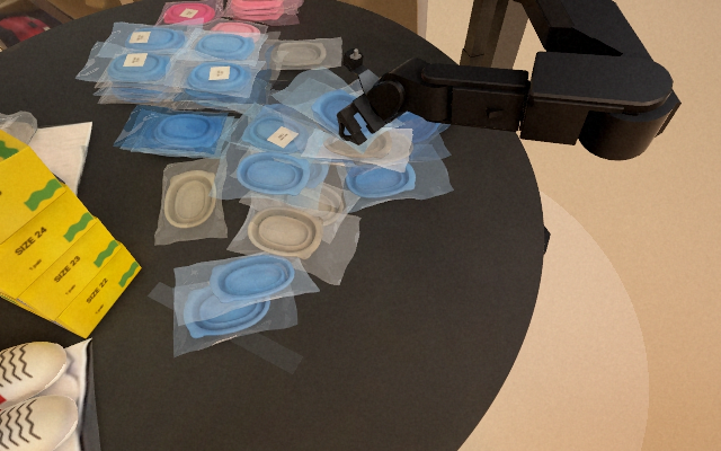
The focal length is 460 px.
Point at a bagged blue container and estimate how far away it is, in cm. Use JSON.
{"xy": [184, 64], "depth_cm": 102.2}
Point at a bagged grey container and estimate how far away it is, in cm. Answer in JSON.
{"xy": [188, 195], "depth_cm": 88.4}
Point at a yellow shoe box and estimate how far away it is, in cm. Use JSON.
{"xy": [67, 273], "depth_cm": 65.2}
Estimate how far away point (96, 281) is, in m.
0.715
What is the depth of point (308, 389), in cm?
68.9
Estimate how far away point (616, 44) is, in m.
0.631
